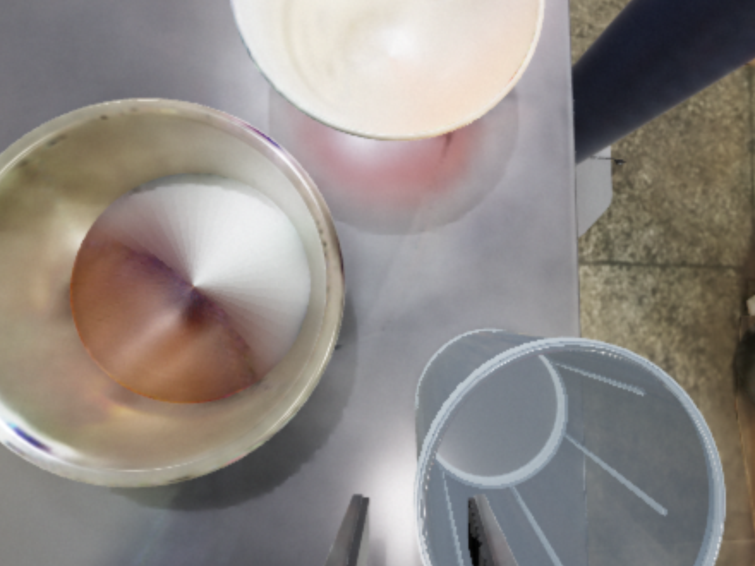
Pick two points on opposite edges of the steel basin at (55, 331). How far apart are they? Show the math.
True size ~ 23.1 cm
Edges: (138, 98), (138, 486)
Apparent size = 486 - 98 = 388 px
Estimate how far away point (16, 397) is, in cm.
22.9
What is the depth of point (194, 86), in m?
0.319
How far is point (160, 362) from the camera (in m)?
0.276
